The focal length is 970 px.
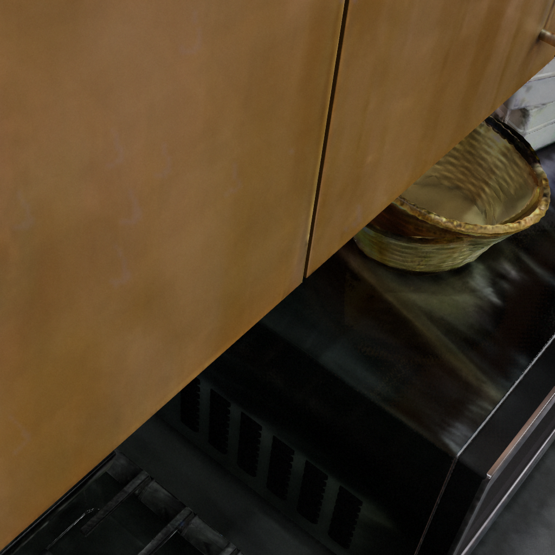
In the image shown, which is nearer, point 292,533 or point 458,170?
point 458,170

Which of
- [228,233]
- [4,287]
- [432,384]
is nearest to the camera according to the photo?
[4,287]

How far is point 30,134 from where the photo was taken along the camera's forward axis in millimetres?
344

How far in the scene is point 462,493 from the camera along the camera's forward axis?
803 mm

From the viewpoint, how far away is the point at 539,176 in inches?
35.02

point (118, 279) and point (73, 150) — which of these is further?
point (118, 279)

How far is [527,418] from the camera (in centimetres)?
81.1

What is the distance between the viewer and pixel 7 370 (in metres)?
0.414

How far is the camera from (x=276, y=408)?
929 millimetres

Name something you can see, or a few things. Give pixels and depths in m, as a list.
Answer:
- wicker basket [393,246]: 0.853 m
- stove grate [126,468]: 0.998 m

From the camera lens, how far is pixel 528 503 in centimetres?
111.1

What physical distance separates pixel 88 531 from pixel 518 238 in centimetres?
50.4

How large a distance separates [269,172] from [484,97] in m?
0.283

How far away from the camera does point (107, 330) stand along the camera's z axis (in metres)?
0.464

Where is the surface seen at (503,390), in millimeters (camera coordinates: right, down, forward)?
(192, 96, 829)

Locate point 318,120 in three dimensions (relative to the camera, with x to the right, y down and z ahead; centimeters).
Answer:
(2.2, -8.5, 52.4)

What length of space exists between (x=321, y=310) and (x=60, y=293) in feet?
1.560

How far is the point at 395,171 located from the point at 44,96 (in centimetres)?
36.2
